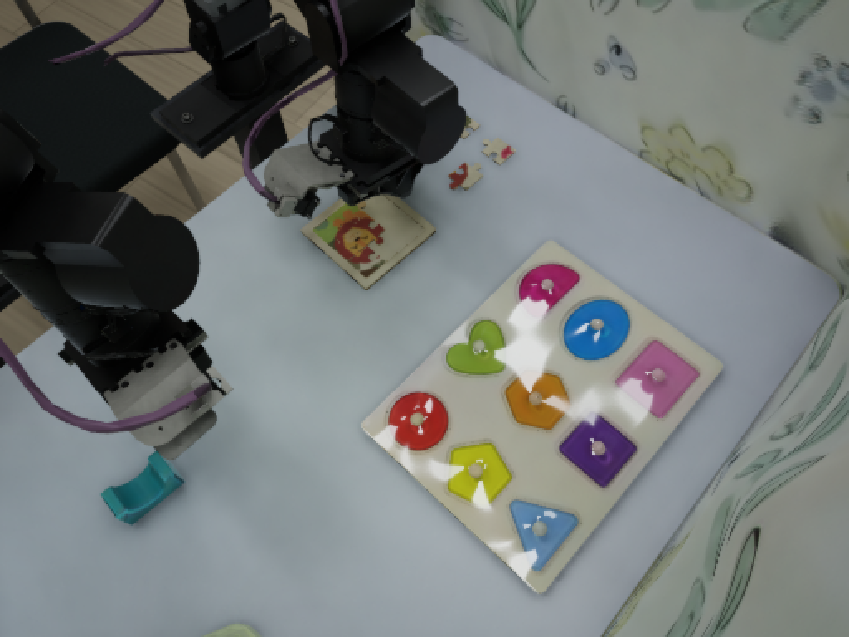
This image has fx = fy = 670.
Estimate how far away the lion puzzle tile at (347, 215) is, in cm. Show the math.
Real size ≈ 3.7 cm
Opposite edges: (333, 216), (366, 214)
Size in the image = √((366 − 333)² + (216 − 214)²) = 33 px
Distance = focal length × real size ÷ size in the image = 670 × 3.7 ÷ 33 = 75.1 cm
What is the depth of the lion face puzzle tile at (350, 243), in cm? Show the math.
Real size ≈ 3.8 cm
Opposite edges: (338, 253), (364, 232)
Size in the image = √((364 − 338)² + (253 − 232)²) = 33 px
Distance = focal length × real size ÷ size in the image = 670 × 3.8 ÷ 33 = 77.2 cm
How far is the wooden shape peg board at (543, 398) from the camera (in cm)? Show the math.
Real size ≈ 22.7 cm
Opposite edges: (462, 322), (632, 482)
Size in the image = √((632 − 462)² + (482 − 322)²) = 233 px
Distance = focal length × real size ÷ size in the image = 670 × 22.7 ÷ 233 = 65.3 cm
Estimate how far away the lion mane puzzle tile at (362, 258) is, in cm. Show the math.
Real size ≈ 3.9 cm
Opposite edges: (351, 248), (376, 270)
Size in the image = √((376 − 351)² + (270 − 248)²) = 33 px
Distance = focal length × real size ÷ size in the image = 670 × 3.9 ÷ 33 = 79.2 cm
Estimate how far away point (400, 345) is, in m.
0.702
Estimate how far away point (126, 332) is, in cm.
45.6
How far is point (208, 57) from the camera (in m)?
0.770
